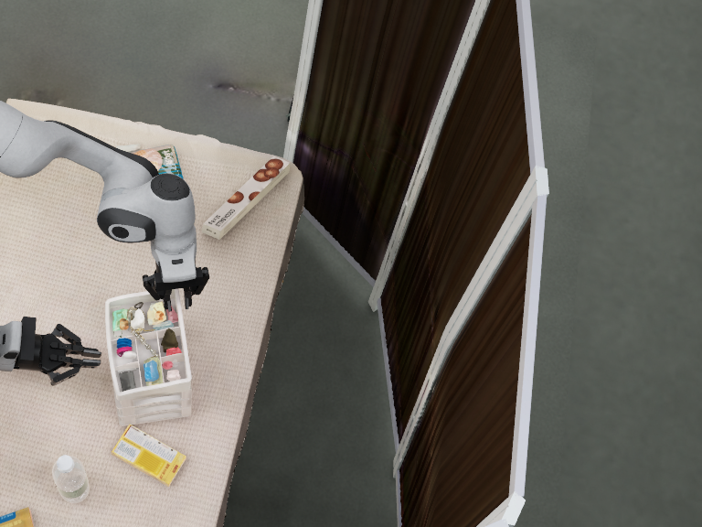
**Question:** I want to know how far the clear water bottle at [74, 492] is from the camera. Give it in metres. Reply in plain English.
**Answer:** 2.33m or so.

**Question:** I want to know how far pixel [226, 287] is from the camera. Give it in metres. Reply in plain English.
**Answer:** 2.68m or so.

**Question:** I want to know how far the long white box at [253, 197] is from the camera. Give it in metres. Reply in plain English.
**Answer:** 2.73m or so.

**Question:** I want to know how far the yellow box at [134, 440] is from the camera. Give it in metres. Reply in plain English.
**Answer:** 2.48m or so.

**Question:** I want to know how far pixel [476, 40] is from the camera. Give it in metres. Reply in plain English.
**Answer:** 2.18m or so.

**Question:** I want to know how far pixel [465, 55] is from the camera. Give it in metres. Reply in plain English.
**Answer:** 2.24m or so.

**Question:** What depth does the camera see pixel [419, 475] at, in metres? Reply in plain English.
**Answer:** Around 2.70m.

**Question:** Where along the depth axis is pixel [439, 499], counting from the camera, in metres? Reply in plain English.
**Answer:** That's 2.11m.

